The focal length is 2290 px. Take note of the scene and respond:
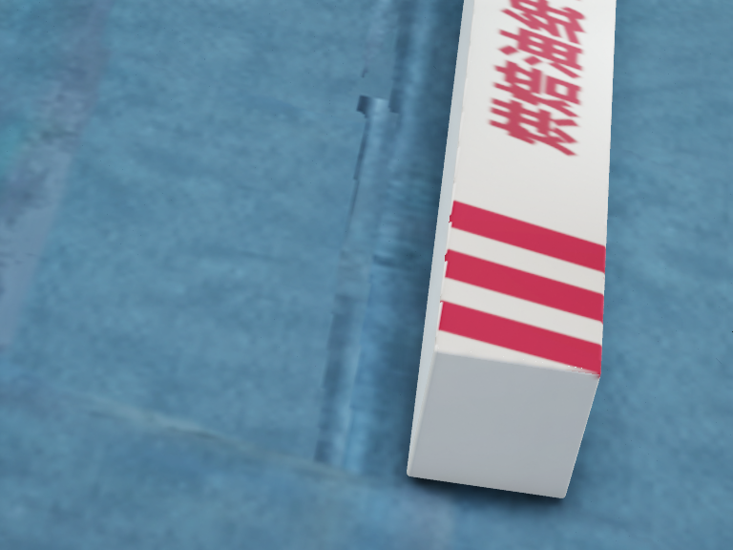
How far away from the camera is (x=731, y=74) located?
2.369ft

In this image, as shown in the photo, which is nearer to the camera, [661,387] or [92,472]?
[92,472]

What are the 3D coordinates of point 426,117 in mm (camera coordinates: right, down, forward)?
(18, -47, 683)

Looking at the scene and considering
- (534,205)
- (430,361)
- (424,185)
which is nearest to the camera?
(430,361)

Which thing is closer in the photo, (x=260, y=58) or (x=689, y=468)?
(x=689, y=468)

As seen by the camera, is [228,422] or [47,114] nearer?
[228,422]

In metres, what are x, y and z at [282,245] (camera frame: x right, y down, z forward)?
(-0.023, -0.008, 0.630)

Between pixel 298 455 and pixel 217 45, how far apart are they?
172 millimetres

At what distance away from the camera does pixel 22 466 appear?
0.555m

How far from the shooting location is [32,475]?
21.78 inches

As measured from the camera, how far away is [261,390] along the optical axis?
58.6 centimetres

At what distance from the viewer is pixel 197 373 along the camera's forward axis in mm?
587

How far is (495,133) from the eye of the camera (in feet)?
1.979

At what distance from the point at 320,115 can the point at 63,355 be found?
0.130 m

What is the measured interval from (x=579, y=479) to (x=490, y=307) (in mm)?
56

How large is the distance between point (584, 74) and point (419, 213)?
0.062m

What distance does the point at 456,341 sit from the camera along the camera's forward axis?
0.542 m

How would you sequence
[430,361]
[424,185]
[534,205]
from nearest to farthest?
[430,361] → [534,205] → [424,185]

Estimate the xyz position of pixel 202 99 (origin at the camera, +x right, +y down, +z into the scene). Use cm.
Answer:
(-4.8, -5.2, 67.4)

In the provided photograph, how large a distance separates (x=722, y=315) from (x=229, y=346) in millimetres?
140

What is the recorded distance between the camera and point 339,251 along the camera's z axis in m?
0.631

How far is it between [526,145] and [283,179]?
83mm

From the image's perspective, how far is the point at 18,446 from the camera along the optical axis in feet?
1.836
